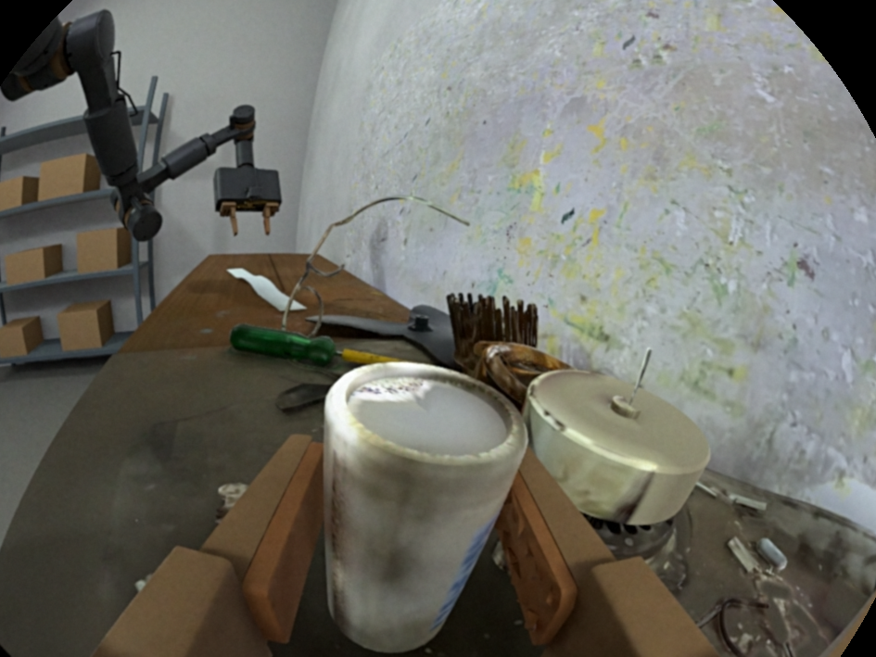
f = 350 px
In this wrist-cam shot, should you move up or down to point straight at the eyeglasses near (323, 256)? Use a full sentence.
=> Seen from the hand camera, aiming at the eyeglasses calls for a shift up.
side-to-side offset of the eyeglasses from fingertips
Use a full sentence.
=> The side offset from the fingertips to the eyeglasses works out to 3.4 inches to the left.
Quick one: lateral offset from the jaws to the green handled screwdriver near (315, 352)? Use a full sentence.
=> Seen from the wrist camera, the green handled screwdriver is offset from the fingertips by 3.1 inches to the left.
How far from the camera would you say the eyeglasses is? Use a full sentence.
=> Seen from the camera, the eyeglasses lie at a depth of 12.9 inches.
How far in front of the tool tip does the green handled screwdriver sit along the gripper's pointing direction, ignoring sideways offset? Use a full sentence.
=> For the fingertips to be even with the green handled screwdriver, the arm must advance 8.9 inches.
